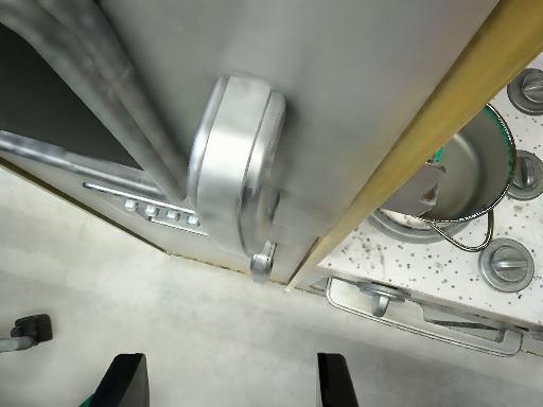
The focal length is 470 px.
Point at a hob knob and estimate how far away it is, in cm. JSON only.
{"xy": [510, 271], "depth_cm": 44.9}
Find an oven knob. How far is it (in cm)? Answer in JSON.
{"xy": [379, 308], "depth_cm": 48.7}
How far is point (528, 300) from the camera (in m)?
0.46
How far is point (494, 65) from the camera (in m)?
0.09
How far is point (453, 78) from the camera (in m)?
0.09
